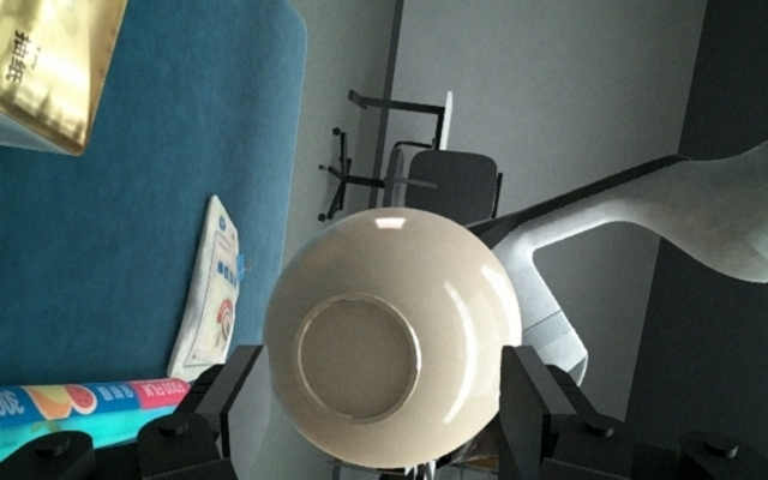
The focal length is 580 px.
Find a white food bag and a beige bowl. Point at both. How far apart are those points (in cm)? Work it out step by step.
White food bag: pixel (220, 274), depth ~ 65.2 cm
Beige bowl: pixel (418, 330), depth ~ 21.4 cm
Gap across the image ~ 19.7 cm
Depth gap = 65.2 - 21.4 = 43.8 cm
Distance = sqrt(gap across the image**2 + depth gap**2) = sqrt(19.7**2 + 43.8**2) = 48.0 cm
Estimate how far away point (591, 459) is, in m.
0.095
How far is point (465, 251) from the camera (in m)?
0.242
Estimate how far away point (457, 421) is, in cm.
22.4
